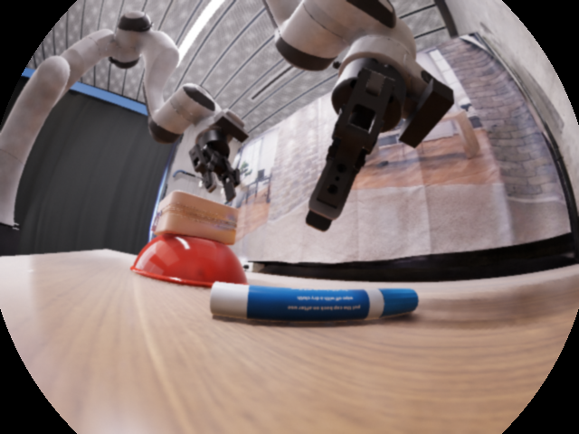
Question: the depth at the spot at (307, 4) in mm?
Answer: ~163 millimetres

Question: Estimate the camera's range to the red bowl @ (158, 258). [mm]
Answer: ~187 millimetres

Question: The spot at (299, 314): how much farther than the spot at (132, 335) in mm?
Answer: ~51 millimetres

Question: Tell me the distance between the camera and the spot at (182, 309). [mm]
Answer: ~93 millimetres

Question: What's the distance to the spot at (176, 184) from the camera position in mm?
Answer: ~1938 millimetres

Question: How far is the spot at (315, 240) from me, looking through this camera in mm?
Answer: ~742 millimetres

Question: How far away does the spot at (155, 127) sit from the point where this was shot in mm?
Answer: ~416 millimetres

